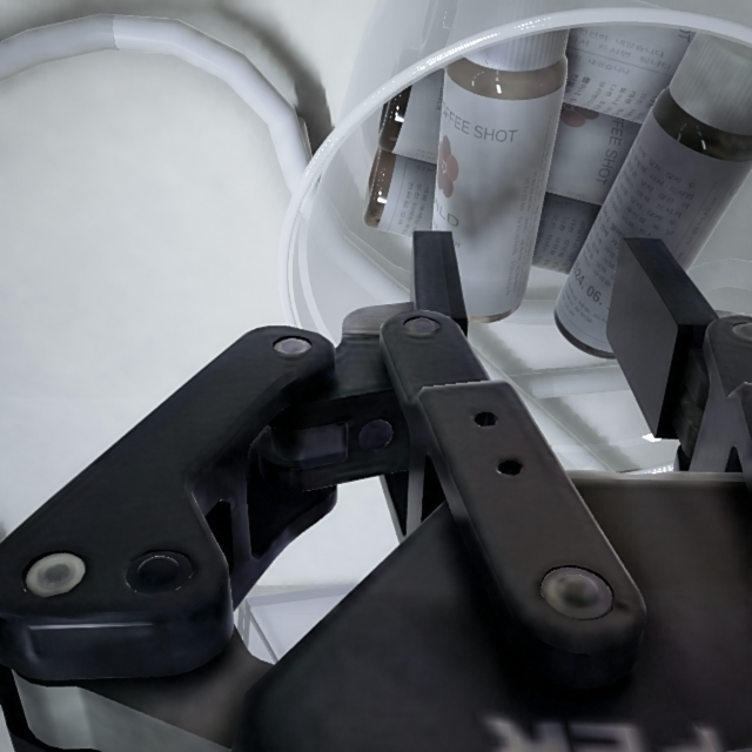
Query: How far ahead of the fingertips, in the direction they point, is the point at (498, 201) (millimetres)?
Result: 18 millimetres
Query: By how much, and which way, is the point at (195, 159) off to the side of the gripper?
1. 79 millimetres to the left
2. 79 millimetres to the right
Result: 1
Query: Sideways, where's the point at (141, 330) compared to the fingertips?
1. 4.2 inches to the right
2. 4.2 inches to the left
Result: 2
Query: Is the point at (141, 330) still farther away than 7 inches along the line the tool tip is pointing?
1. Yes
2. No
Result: 2
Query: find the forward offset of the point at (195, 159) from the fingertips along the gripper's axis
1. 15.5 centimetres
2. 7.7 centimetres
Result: 2
